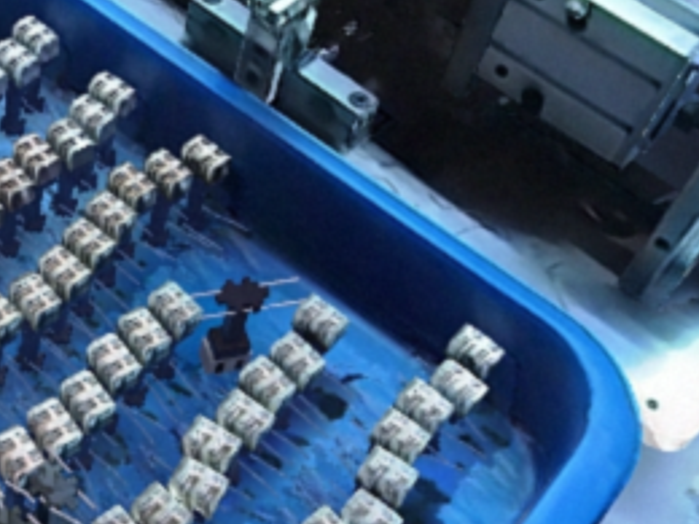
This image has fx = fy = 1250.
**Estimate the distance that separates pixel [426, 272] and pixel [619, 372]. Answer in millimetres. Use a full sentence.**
The direct distance between pixel [426, 272] and pixel [619, 372] works out to 78 mm.

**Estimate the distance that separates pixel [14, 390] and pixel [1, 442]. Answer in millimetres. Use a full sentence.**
The direct distance between pixel [14, 390] and pixel [1, 442] works out to 67 mm.

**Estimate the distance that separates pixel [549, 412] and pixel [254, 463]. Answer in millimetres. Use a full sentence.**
The direct distance between pixel [549, 412] and pixel [254, 463] works out to 112 mm.

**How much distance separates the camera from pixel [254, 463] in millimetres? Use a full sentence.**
From the look of it, pixel [254, 463] is 475 mm from the camera.

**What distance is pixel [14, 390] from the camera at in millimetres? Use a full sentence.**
Relative to the camera, pixel [14, 390] sits at a depth of 466 mm.

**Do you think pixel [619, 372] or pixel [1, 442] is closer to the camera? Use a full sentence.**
Between pixel [619, 372] and pixel [1, 442], the one closer to the camera is pixel [1, 442].

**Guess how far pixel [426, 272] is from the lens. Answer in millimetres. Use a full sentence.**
The picture puts pixel [426, 272] at a depth of 490 mm.

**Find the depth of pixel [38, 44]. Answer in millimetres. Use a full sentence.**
Pixel [38, 44] is at a depth of 515 mm.

